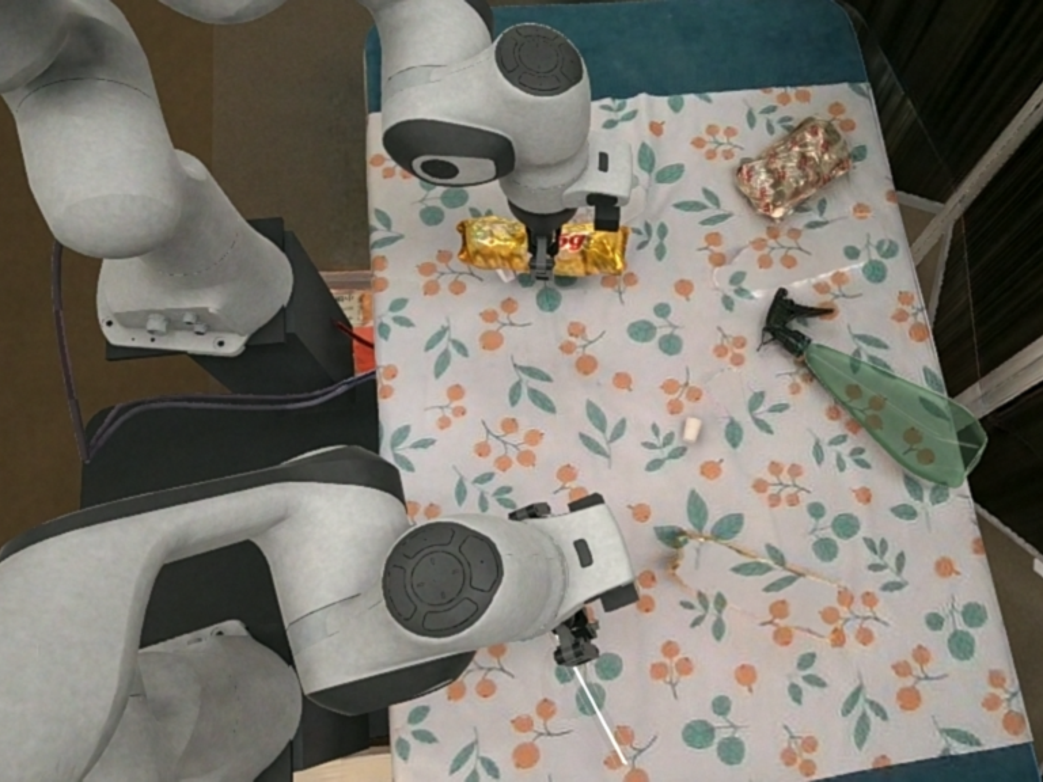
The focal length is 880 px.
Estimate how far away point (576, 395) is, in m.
1.077
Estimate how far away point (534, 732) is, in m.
0.954
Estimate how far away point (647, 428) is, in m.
1.072
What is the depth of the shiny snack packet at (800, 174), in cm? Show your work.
Real size ≈ 8.6 cm
Edge pixels: (777, 142), (814, 192)
Size in the image = √((814 − 777)² + (192 − 142)²) = 62 px
Depth = focal length × real size ÷ size in the image = 880 × 8.6 ÷ 62 = 122.1 cm
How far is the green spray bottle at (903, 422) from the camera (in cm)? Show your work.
Real size ≈ 20.3 cm
Edge pixels: (821, 381), (978, 459)
Size in the image = √((978 − 821)² + (459 − 381)²) = 175 px
Depth = focal length × real size ÷ size in the image = 880 × 20.3 ÷ 175 = 102.1 cm
